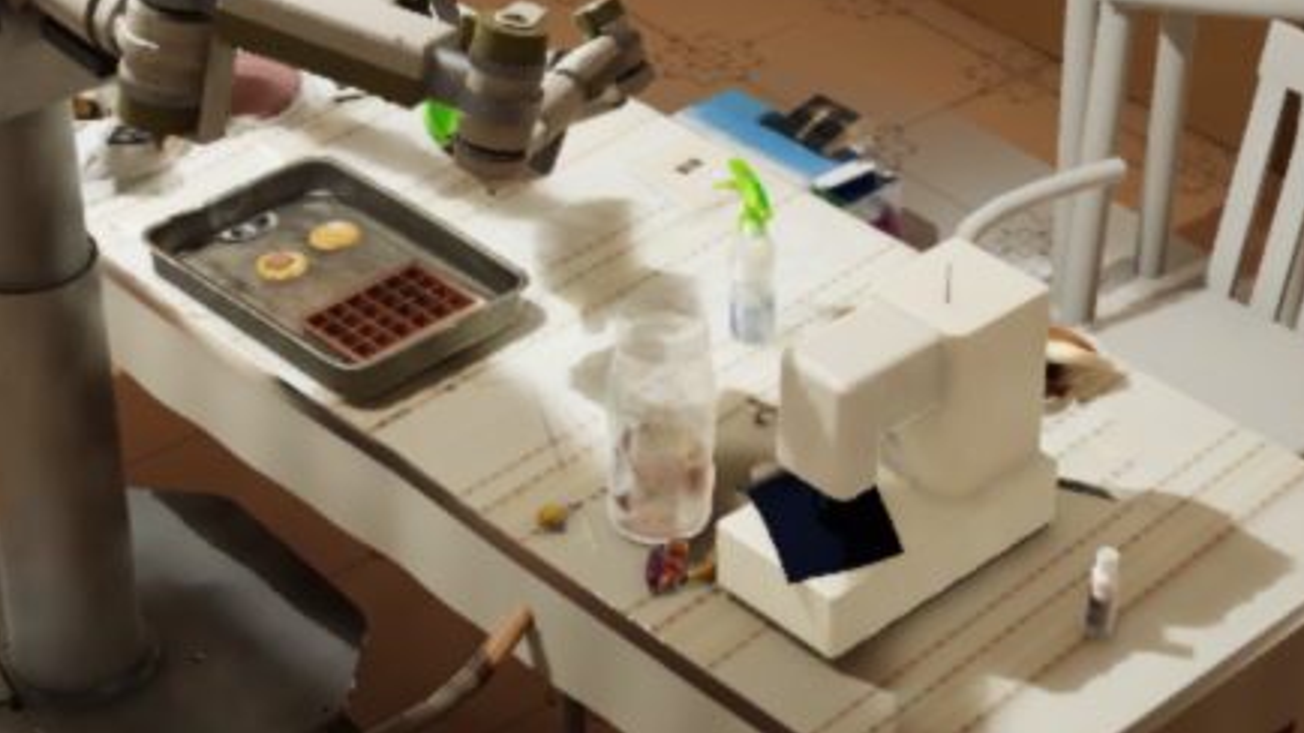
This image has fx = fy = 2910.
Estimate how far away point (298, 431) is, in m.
3.369
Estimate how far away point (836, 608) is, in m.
2.895
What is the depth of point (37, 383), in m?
3.206
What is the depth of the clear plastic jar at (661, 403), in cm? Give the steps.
Actual size ≈ 27.1 cm
Edges: (661, 291), (661, 542)
Size in the image = 542 - 291 = 251 px
Distance = focal length × actual size / size in the image = 2910 × 27.1 / 251 = 314.2 cm
